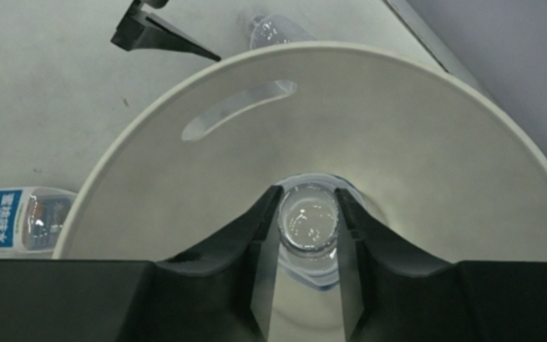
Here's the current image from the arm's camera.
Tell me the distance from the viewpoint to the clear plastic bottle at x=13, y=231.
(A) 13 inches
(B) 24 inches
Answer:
A
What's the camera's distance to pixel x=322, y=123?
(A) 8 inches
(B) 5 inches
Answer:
A
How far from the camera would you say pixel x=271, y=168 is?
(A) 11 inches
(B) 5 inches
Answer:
A
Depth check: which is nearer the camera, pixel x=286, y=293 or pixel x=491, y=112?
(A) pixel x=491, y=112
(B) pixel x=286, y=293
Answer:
A
